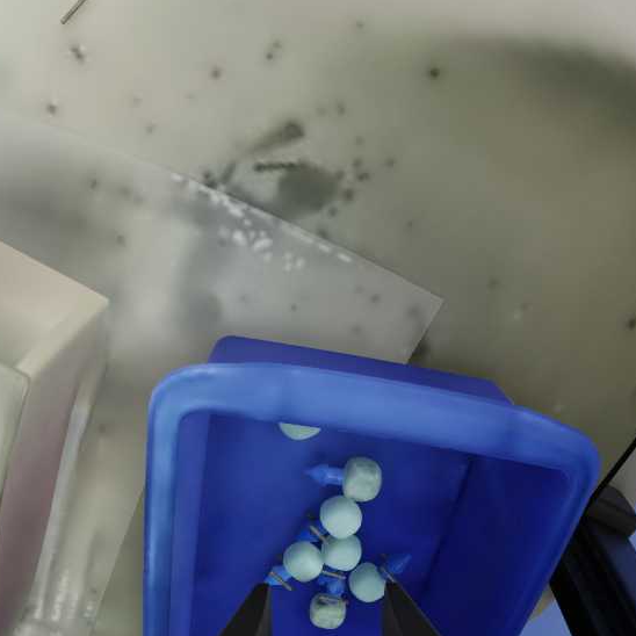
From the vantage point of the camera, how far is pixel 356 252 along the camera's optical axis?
16.7cm

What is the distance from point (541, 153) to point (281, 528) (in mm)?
139

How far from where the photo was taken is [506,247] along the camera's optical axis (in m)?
0.167

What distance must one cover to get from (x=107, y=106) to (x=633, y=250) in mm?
151

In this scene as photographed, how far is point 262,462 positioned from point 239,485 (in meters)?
0.011

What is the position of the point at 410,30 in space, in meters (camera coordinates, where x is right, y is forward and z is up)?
(0.023, 0.148, 0.075)

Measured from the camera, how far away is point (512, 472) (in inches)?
6.23

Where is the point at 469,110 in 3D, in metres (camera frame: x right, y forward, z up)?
(0.039, 0.155, 0.056)

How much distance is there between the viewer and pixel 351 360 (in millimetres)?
168

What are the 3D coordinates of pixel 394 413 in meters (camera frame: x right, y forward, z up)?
(0.015, 0.120, -0.019)

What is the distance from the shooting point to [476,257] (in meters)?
0.168

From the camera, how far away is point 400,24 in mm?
148

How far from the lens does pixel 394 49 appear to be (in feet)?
0.492

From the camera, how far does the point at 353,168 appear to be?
160 millimetres

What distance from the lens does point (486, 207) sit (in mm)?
163

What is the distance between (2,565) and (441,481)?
134 mm
